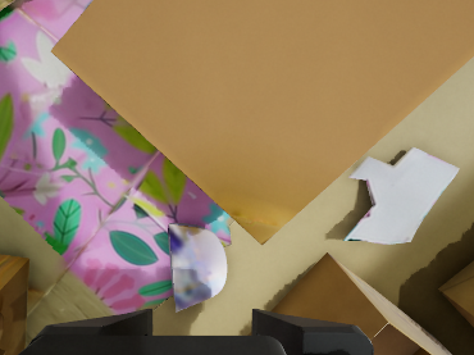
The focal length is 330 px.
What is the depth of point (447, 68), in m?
0.122
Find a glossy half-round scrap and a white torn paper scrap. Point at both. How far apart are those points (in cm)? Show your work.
Glossy half-round scrap: pixel (188, 267), depth: about 21.1 cm
White torn paper scrap: pixel (393, 222), depth: about 19.4 cm
Gap across the image: about 12.6 cm
Depth gap = 21.1 - 19.4 = 1.7 cm
Total distance = sqrt(gap across the image^2 + depth gap^2) = sqrt(12.6^2 + 1.7^2) = 12.7 cm
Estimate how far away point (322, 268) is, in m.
0.213
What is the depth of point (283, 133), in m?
0.127
